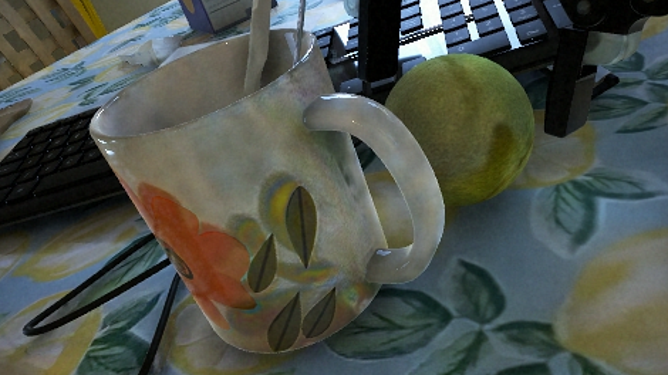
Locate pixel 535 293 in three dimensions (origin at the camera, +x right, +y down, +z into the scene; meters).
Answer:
(0.071, 0.038, 0.198)

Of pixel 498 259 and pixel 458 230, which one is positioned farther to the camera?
pixel 458 230

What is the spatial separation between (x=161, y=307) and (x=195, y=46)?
1.531ft

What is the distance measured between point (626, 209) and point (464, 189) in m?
0.064

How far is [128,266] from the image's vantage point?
305 mm

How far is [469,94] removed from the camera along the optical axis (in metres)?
0.211

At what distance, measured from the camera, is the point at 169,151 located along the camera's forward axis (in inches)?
6.48

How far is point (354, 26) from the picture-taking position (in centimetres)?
38.9

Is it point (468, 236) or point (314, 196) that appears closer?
point (314, 196)

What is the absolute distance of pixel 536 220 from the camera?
8.98 inches

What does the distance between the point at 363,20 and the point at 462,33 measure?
0.099 metres

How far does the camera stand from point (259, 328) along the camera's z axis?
0.673 feet

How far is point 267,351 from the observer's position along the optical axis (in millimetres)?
212

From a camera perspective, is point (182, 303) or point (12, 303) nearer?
point (182, 303)

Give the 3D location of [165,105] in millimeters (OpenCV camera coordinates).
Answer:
(-68, -33, 229)

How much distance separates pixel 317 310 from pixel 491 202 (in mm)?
95

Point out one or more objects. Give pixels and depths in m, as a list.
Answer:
- white mug [289,274]: 0.192 m
- wooden utensil [2,117]: 0.646 m
- crumpled white tissue [141,56]: 0.659 m
- black cable [30,333]: 0.257 m

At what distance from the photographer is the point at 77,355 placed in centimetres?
25.7
